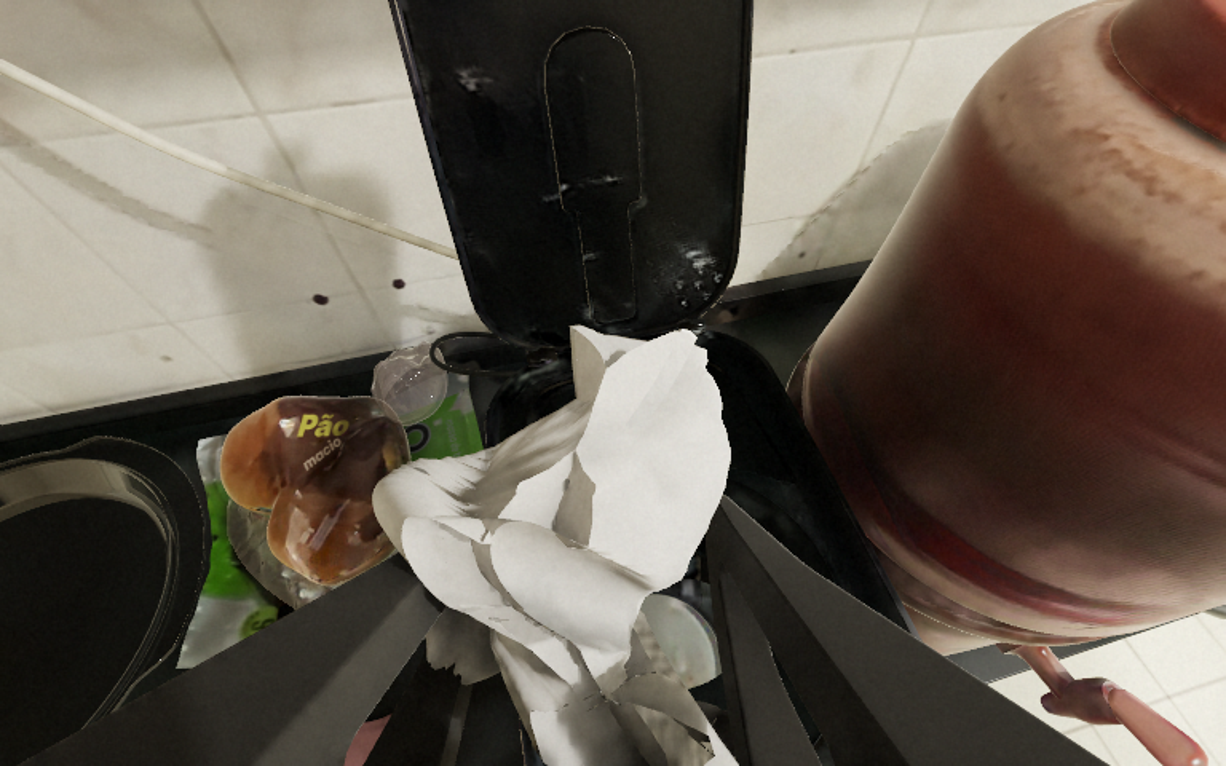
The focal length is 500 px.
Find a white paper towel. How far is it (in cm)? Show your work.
Location: (535, 549)
Opposite edges: (400, 552), (699, 544)
Size in pixels = √((699 - 400)² + (552 - 544)²) = 299 px
Actual size ≈ 4.2 cm
Distance = focal length × actual size / size in pixels = 500 × 4.2 / 299 = 7.0 cm
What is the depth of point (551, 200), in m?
0.21
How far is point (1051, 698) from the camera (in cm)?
28.8
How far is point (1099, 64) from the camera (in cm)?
14.5
